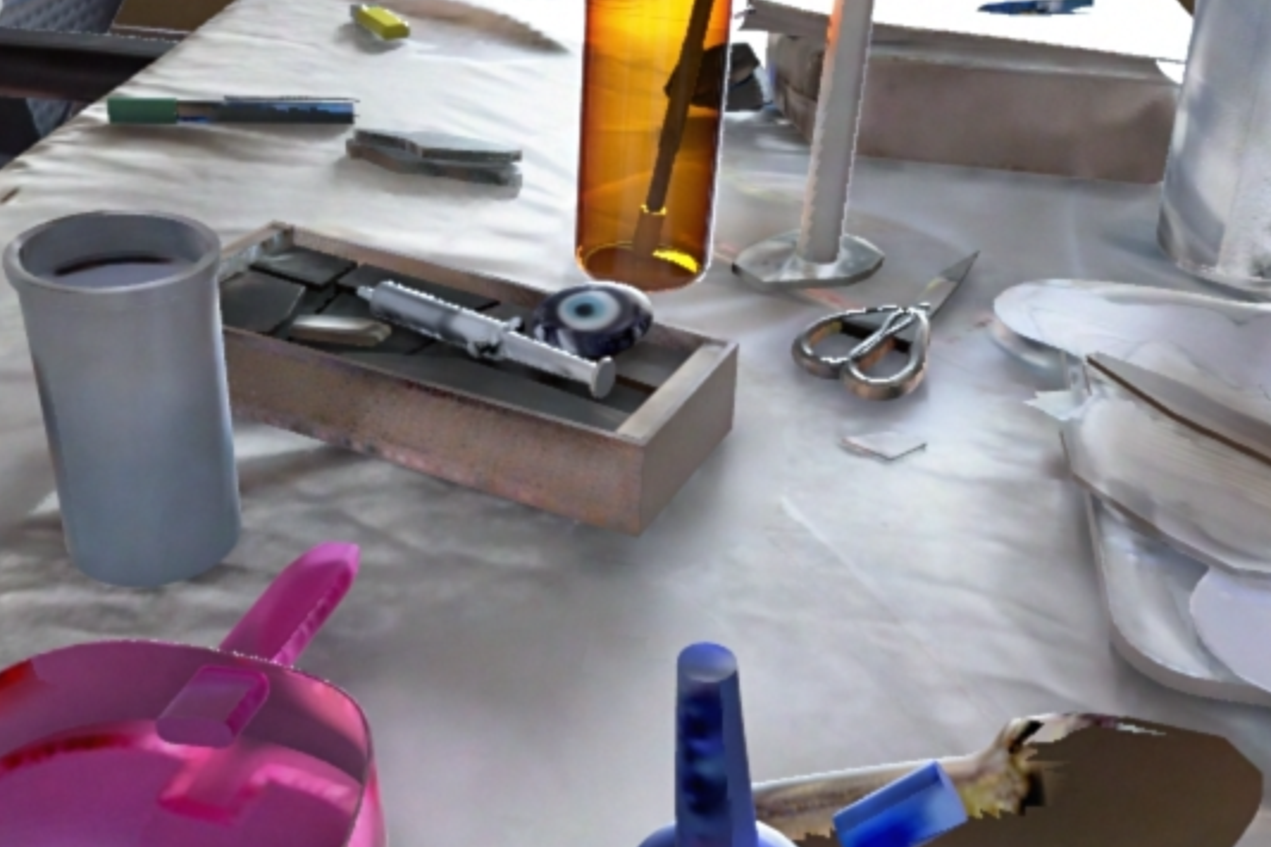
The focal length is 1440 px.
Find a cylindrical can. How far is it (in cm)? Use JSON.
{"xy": [153, 349], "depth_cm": 43.8}
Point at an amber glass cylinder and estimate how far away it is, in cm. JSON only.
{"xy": [649, 211], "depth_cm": 66.9}
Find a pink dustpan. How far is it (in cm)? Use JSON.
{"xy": [132, 805], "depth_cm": 38.7}
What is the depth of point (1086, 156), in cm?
86.7
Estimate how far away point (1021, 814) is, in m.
0.361
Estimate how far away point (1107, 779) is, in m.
0.356
